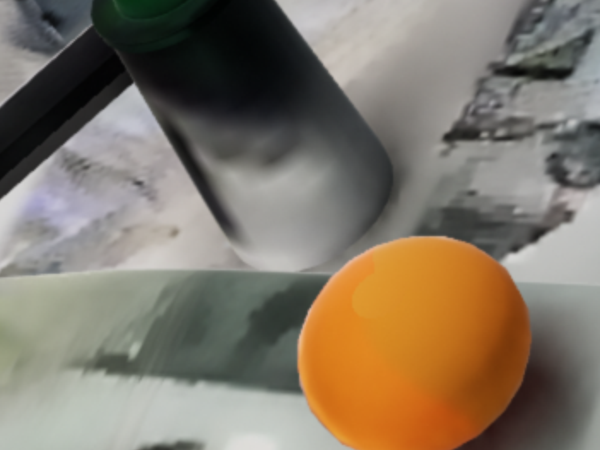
How far is the orange ball near (416, 343) from where the picture was taken? Round it.
Answer:
Its depth is about 10 in.
Which is more close to camera, the green capped gray spool near (170, 12) or pixel (421, 447)?
Answer:
Pixel (421, 447), I think.
I wonder if pixel (332, 219) is further away from the camera than pixel (267, 397). True or false?
Answer:
true
